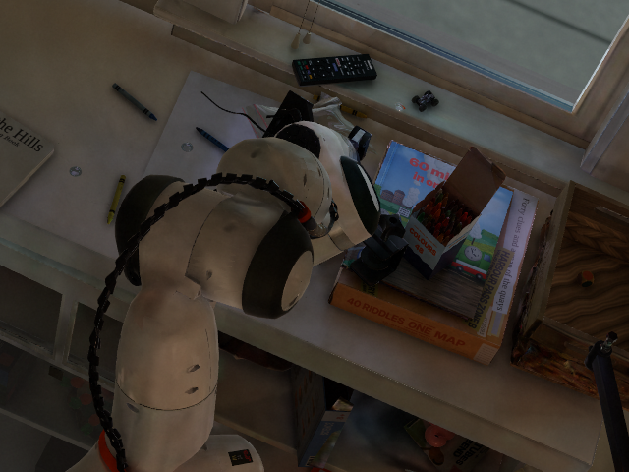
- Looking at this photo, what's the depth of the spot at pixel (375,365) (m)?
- Its depth is about 1.96 m.
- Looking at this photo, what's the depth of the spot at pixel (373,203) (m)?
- Its depth is about 1.82 m.
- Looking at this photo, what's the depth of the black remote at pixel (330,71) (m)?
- Its depth is about 2.14 m.
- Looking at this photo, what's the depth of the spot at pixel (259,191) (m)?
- Its depth is about 1.49 m.
